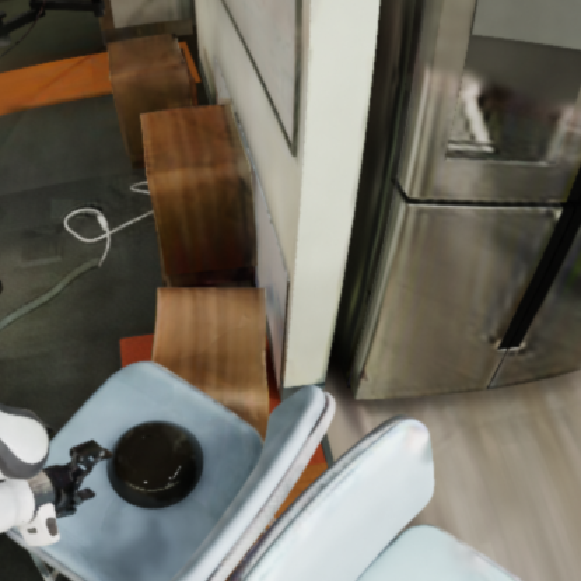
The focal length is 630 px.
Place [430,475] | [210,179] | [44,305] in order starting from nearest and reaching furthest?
1. [430,475]
2. [210,179]
3. [44,305]

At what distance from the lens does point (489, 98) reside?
1.258 m

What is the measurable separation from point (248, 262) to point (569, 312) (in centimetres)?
111.3

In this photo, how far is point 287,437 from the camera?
0.965 meters

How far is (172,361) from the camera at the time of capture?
1.691 meters

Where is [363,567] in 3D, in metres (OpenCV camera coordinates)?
(0.150, 0.500, 1.092)

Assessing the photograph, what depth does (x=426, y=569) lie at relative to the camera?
111.7 centimetres

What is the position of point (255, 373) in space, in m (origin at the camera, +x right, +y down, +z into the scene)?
(-0.094, 0.222, 1.692)

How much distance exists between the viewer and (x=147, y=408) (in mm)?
1303

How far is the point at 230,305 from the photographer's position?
184.5 cm

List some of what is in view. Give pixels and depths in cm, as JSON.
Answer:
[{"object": "wooden stool", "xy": [181, 161], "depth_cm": 210.7}]

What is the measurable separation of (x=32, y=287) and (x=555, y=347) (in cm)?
193.8

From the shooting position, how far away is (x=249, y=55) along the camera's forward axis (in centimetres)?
182.3

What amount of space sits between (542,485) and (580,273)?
70.4cm

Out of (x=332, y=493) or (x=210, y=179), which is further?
(x=210, y=179)

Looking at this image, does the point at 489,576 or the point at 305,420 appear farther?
the point at 489,576

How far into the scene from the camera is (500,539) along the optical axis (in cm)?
179.6

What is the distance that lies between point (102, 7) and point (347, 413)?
145.9 centimetres
